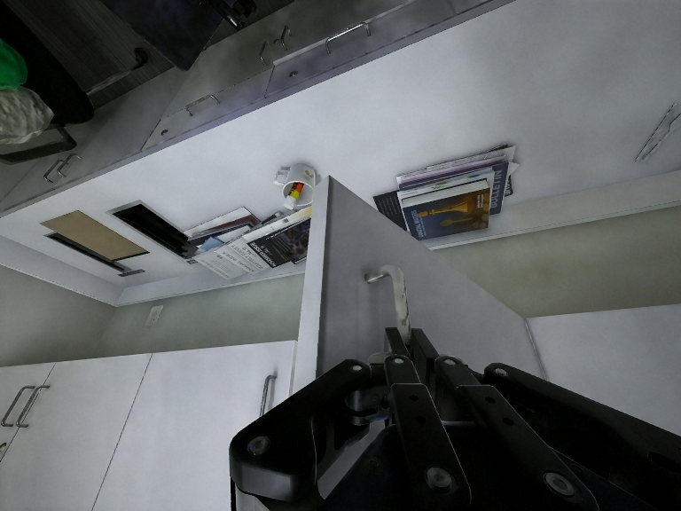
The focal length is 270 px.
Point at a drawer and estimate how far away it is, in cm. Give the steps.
Position in the image: (355, 38)
Edge pixels: (270, 79), (446, 2)
Size in pixels = sqrt((446 - 270)**2 + (79 - 2)**2) = 192 px
Physical size ~ 43.9 cm
Depth = focal length * physical size / size in pixels = 270 * 43.9 / 192 = 61.7 cm
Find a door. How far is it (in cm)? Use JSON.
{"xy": [60, 436], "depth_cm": 71.0}
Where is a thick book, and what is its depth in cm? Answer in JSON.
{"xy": [457, 205], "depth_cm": 79.3}
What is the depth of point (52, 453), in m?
0.690
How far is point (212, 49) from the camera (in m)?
1.151
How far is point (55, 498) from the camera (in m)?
0.619
